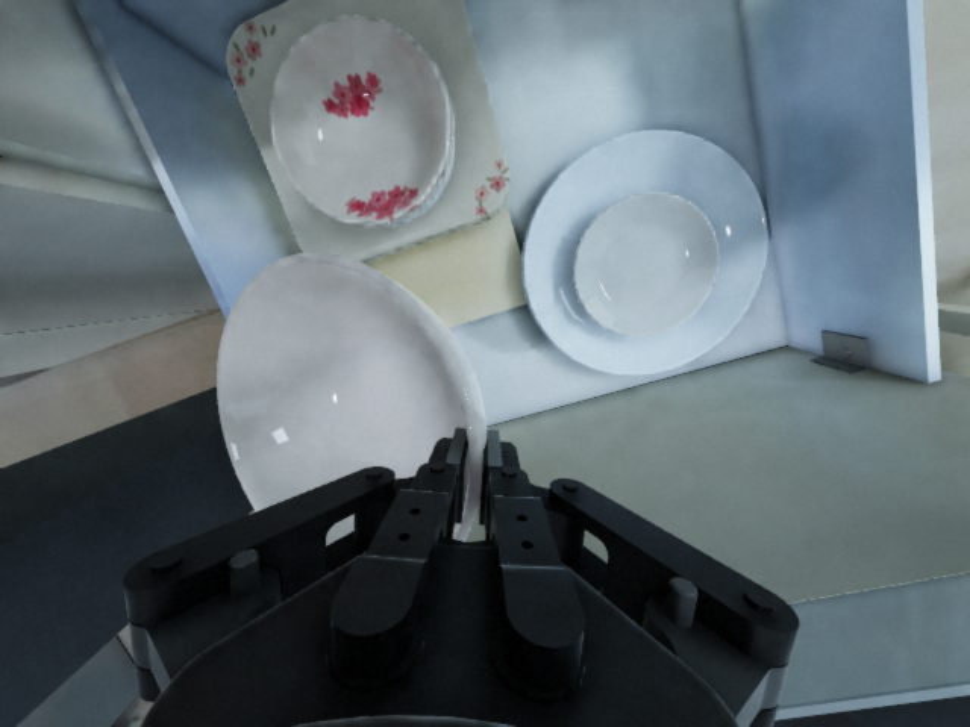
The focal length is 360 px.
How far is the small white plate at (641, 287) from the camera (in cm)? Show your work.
True size ≈ 15.1 cm
Edges: (584, 233), (708, 295)
Size in pixels = √((708 - 584)² + (295 - 233)²) = 139 px
Depth = focal length × true size / size in pixels = 360 × 15.1 / 139 = 39.1 cm
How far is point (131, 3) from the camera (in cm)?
30.3
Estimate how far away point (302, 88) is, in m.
0.324
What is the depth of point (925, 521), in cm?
18.7
